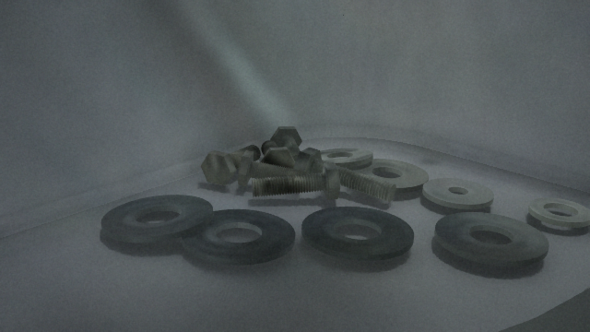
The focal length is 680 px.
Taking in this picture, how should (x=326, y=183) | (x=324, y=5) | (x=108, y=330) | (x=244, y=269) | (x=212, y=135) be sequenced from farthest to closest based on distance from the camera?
1. (x=324, y=5)
2. (x=212, y=135)
3. (x=326, y=183)
4. (x=244, y=269)
5. (x=108, y=330)

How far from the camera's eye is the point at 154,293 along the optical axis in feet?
0.499

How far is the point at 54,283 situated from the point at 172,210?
41 millimetres

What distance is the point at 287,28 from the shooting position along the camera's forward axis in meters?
0.240

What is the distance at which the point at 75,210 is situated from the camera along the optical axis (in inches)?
7.29

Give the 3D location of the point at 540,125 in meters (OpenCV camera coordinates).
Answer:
(0.081, -0.013, 0.226)

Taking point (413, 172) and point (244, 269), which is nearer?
point (244, 269)

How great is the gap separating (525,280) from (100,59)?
124 mm

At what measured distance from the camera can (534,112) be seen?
227 mm

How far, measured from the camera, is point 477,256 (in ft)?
0.546

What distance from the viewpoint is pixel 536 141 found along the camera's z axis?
228 millimetres

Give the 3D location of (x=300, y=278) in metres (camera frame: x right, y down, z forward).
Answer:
(0.001, 0.026, 0.162)

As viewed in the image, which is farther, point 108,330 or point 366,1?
point 366,1

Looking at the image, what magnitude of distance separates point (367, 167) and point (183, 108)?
0.062 m

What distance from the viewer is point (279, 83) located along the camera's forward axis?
0.243 metres

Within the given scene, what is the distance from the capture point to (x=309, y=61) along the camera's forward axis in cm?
25.0

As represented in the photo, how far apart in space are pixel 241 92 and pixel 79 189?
0.217 ft
